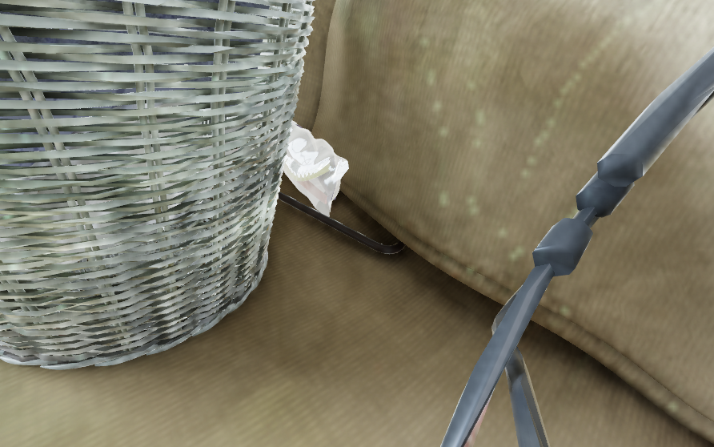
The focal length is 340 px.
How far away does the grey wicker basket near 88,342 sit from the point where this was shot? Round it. about 7 inches
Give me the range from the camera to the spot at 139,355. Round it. about 7 inches
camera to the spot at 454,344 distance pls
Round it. about 9 inches
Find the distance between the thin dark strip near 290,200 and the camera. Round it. about 12 inches
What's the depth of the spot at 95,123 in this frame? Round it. about 4 inches
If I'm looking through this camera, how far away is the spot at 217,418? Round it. about 6 inches
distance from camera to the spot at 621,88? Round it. about 7 inches
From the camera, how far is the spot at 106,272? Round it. about 6 inches
